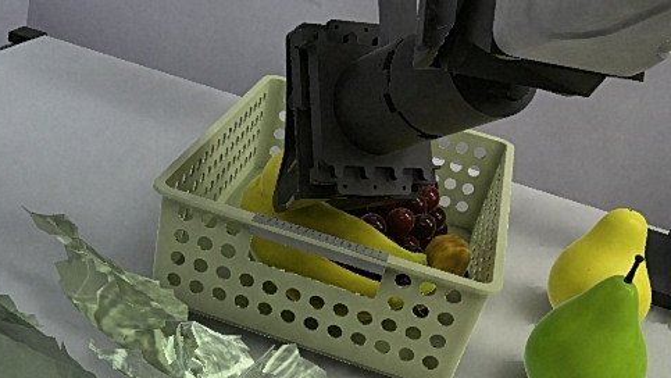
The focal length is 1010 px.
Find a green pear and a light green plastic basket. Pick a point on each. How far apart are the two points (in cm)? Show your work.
Green pear: pixel (591, 350), depth ≈ 59.0 cm
Light green plastic basket: pixel (191, 268), depth ≈ 61.7 cm
Gap across the image ≈ 23.9 cm
Depth gap = 61.7 − 59.0 = 2.7 cm
Straight-line distance = √(gap across the image² + depth gap²) = √(23.9² + 2.7²) = 24.1 cm
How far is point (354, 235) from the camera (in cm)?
61.4
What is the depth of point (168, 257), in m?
0.618
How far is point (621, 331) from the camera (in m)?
0.589
